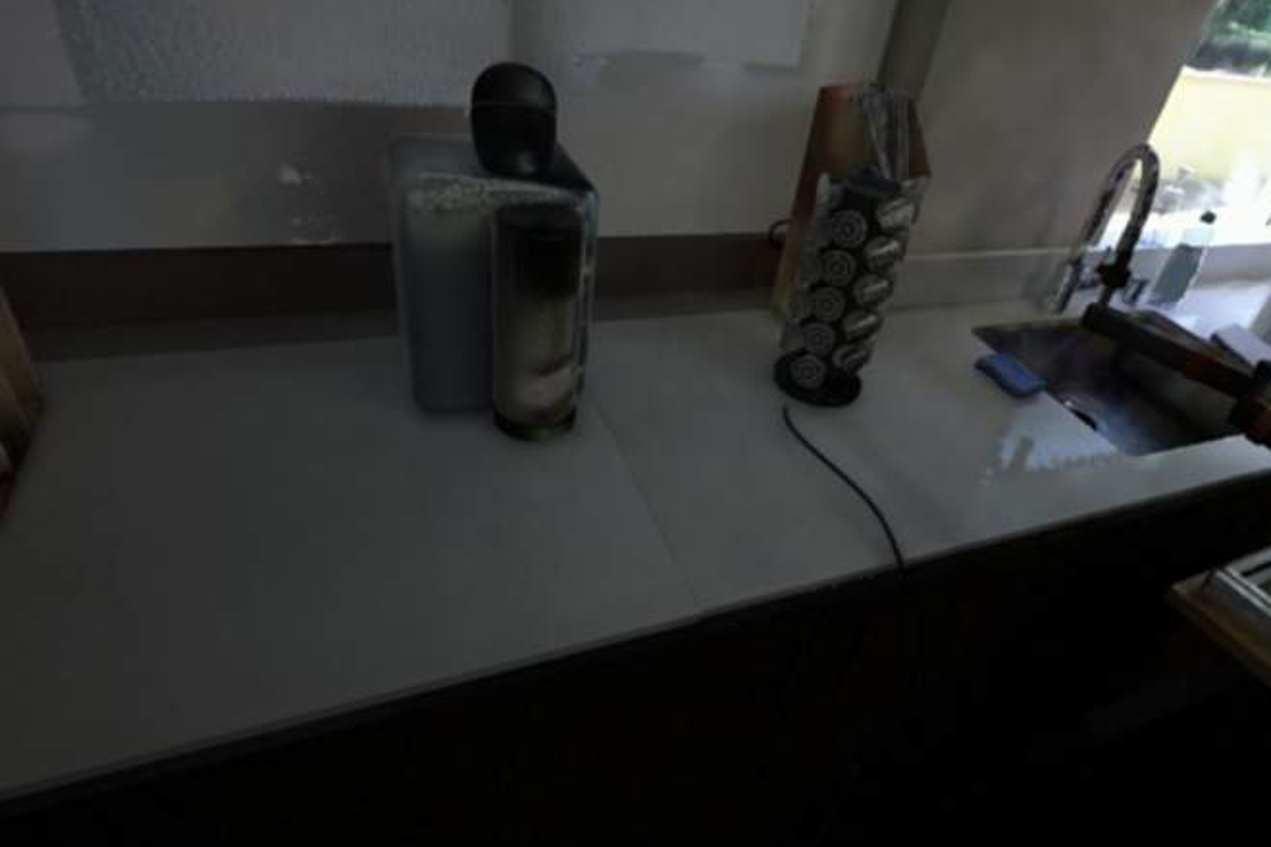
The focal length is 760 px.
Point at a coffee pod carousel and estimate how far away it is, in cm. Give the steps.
Location: (836, 324)
Opposite edges: (801, 402), (878, 168)
Size in pixels = √((878 − 801)² + (402 − 168)²) = 246 px
Physical size ≈ 36.5 cm
Depth = focal length × physical size ÷ size in pixels = 760 × 36.5 ÷ 246 = 112.8 cm
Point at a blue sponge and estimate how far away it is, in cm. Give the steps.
Location: (1027, 384)
Opposite edges: (986, 356), (1034, 394)
Size in pixels = √((1034 − 986)² + (394 − 356)²) = 61 px
Physical size ≈ 10.8 cm
Depth = focal length × physical size ÷ size in pixels = 760 × 10.8 ÷ 61 = 134.6 cm
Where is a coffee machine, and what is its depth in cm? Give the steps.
Location: (524, 351)
Opposite edges: (482, 71), (513, 438)
Size in pixels = √((513 − 482)² + (438 − 71)²) = 368 px
Physical size ≈ 45.1 cm
Depth = focal length × physical size ÷ size in pixels = 760 × 45.1 ÷ 368 = 93.1 cm
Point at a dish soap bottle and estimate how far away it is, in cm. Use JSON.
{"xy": [1187, 268], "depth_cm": 170.1}
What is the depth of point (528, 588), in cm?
82.5
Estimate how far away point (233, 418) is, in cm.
96.9
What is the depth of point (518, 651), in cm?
75.9
